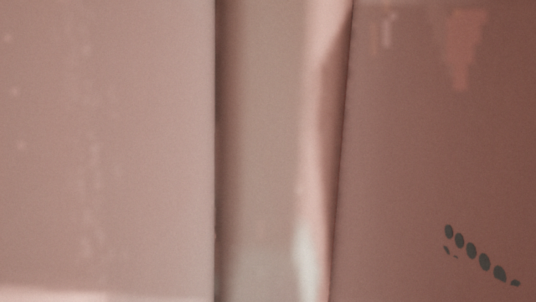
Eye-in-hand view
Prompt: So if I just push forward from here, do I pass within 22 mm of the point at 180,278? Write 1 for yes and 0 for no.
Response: 0

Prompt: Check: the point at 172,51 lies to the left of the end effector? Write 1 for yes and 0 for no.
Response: 1

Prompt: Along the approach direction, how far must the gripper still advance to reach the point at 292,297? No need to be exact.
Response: Approx. 0.09 m

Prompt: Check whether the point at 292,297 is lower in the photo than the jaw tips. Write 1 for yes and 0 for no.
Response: 1

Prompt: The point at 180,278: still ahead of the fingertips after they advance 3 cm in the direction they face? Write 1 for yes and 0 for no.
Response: 0

